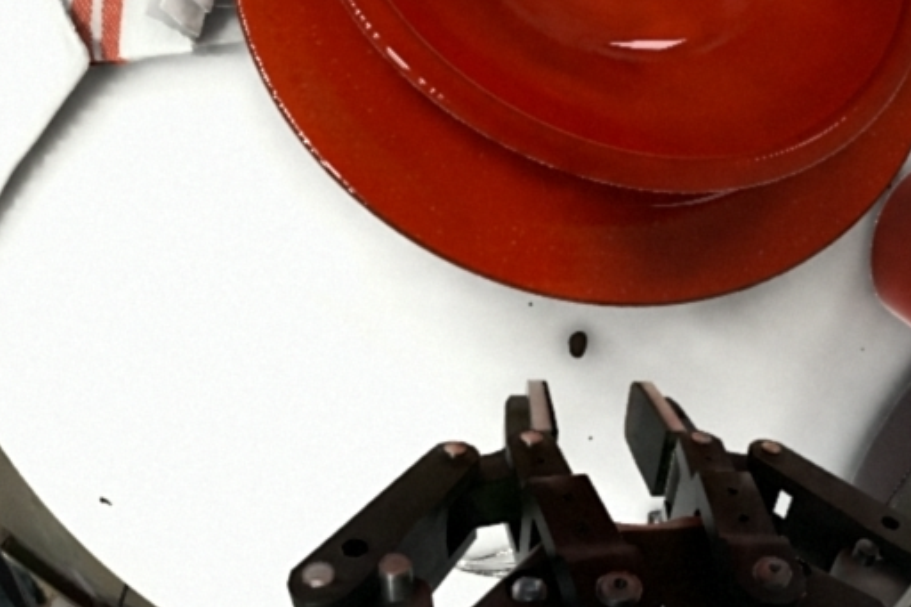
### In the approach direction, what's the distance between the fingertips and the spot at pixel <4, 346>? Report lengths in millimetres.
40 millimetres

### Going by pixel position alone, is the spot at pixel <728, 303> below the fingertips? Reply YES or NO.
NO

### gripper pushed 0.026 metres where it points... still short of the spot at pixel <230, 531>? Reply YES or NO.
YES

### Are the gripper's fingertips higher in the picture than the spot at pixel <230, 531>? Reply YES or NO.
YES

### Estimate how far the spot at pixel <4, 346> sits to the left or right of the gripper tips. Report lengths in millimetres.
Left: 313 millimetres

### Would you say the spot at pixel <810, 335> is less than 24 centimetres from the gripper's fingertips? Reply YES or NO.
YES

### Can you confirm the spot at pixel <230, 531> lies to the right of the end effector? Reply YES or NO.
NO

